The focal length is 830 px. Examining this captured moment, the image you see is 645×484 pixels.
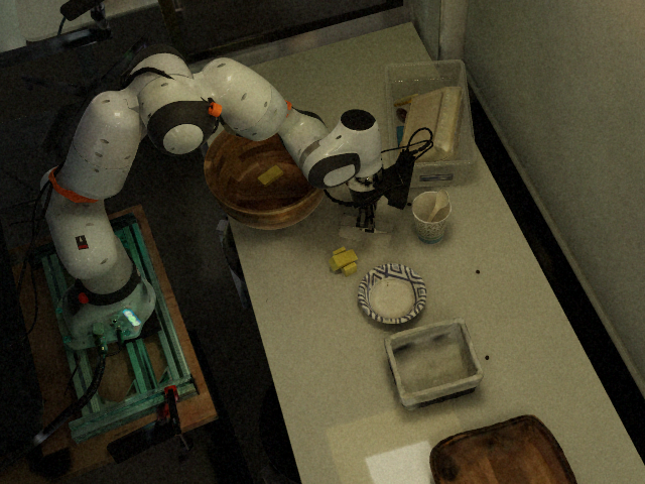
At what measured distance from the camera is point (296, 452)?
170.3 centimetres

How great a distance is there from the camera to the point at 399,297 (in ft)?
6.156

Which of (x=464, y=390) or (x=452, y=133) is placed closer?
(x=464, y=390)

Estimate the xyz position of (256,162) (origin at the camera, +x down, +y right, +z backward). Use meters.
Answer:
(-0.200, -0.167, -2.088)

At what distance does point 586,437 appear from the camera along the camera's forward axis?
65.78 inches

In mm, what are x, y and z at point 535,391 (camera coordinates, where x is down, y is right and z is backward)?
(312, 444, -1731)

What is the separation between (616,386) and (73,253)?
1.245 m

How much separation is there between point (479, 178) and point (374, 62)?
486 millimetres

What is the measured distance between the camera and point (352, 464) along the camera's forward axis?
1.680m

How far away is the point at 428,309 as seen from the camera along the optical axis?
6.092 feet

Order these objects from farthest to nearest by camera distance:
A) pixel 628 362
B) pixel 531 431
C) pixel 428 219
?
pixel 428 219 → pixel 628 362 → pixel 531 431

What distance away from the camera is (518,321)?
1822mm

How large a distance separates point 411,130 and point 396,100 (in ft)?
0.641

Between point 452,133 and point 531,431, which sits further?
point 452,133

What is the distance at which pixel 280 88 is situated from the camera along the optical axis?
89.07 inches

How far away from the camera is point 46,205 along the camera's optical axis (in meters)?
1.518

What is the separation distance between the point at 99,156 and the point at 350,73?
1025 millimetres

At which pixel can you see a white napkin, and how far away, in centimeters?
[379,238], 196.8 centimeters
